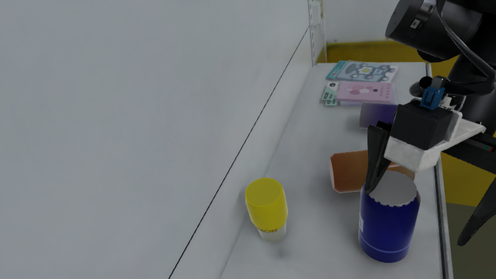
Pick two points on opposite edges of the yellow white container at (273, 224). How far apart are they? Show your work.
Actual size ≈ 5.4 cm
Edge pixels: (249, 215), (286, 204)
Size in the image = √((286 − 249)² + (215 − 204)²) = 39 px
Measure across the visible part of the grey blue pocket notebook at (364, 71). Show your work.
Actual size ≈ 15.4 cm
Edge pixels: (332, 69), (395, 73)
Size in the image = √((395 − 332)² + (73 − 69)²) = 63 px
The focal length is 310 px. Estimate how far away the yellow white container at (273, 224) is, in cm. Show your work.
Distance = focal length × actual size / size in the image = 310 × 5.4 / 39 = 42.9 cm
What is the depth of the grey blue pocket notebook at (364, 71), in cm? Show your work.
Distance = focal length × actual size / size in the image = 310 × 15.4 / 63 = 75.8 cm
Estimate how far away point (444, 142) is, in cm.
23.9
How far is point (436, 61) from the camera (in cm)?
30.9
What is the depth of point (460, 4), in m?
0.262
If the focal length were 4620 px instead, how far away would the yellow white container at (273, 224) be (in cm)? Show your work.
Distance = focal length × actual size / size in the image = 4620 × 5.4 / 39 = 639.7 cm
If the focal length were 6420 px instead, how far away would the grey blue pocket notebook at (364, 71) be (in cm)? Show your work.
Distance = focal length × actual size / size in the image = 6420 × 15.4 / 63 = 1569.3 cm
